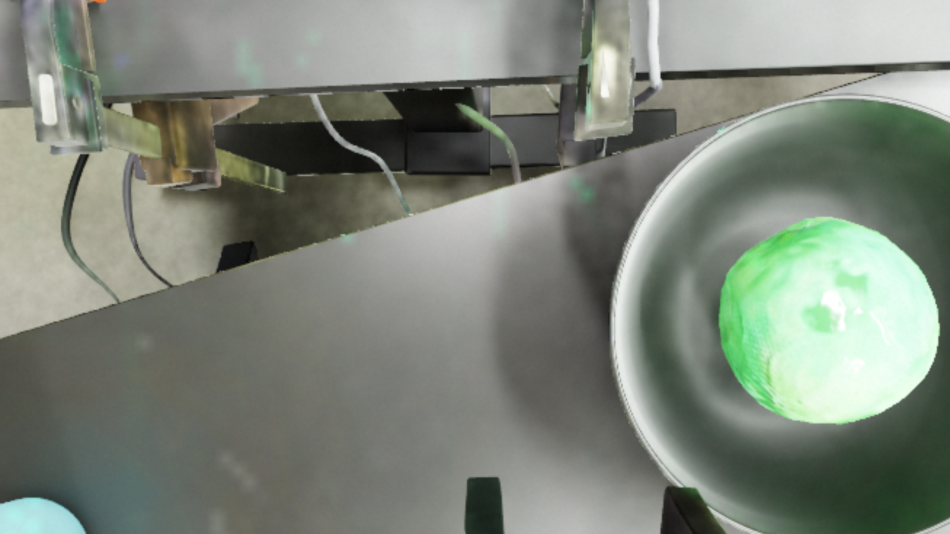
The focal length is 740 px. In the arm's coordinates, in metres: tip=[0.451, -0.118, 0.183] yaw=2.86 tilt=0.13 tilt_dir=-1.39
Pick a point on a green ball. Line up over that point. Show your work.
Green ball: pixel (831, 316)
Spot straight below the gripper: (546, 391)
Gap right in the image ≈ 0.093 m
Gap up in the image ≈ 0.047 m
Image right, in the arm's axes = (cos(yaw), sin(yaw)) = (cos(2.86), sin(2.86)) = (-0.961, 0.278)
Image up, in the arm's axes = (-sin(yaw), cos(yaw)) = (-0.278, -0.961)
Move = gap right × image right + gap up × image up = 0.093 × (-0.961, 0.278) + 0.047 × (-0.278, -0.961) = (-0.102, -0.019) m
New position = tip + move = (0.451, -0.118) + (-0.102, -0.019) = (0.349, -0.137) m
Distance to move = √((-0.102)² + (-0.019)²) = 0.104 m
Already lined up (within 0.02 m)? 0.104 ≥ 0.02, so no
